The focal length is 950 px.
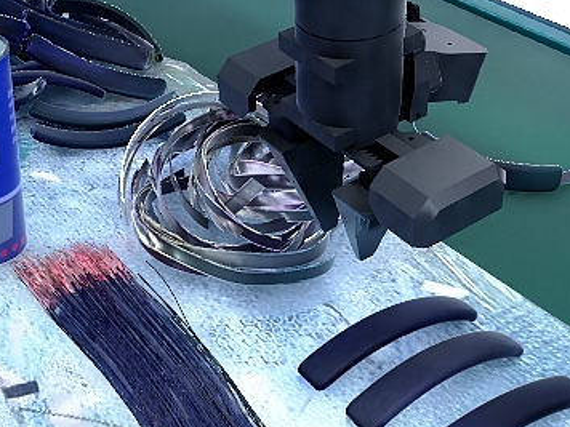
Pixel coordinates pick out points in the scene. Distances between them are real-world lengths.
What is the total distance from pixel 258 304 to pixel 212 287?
0.04m

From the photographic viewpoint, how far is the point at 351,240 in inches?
22.10

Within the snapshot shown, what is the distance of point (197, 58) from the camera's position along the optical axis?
1065mm

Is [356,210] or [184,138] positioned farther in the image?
[184,138]

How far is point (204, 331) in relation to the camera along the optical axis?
2.123 ft

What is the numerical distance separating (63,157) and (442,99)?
0.41 meters

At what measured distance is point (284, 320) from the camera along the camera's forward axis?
2.177 ft

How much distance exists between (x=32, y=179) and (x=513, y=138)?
1.517ft

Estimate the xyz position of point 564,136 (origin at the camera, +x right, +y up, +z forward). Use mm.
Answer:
(273, 75, 956)

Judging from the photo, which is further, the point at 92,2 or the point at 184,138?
the point at 92,2

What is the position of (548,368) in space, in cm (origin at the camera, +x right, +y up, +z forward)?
(17.4, -10.3, 64.1)

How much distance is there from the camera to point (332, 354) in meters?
0.61

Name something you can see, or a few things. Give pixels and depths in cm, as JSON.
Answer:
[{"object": "dark sleeve", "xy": [418, 311], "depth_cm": 63.9}]

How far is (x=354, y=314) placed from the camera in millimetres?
675

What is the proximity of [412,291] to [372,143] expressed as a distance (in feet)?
0.71

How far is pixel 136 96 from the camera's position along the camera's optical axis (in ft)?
3.06

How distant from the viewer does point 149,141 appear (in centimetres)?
86.9

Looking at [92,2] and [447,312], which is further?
[92,2]
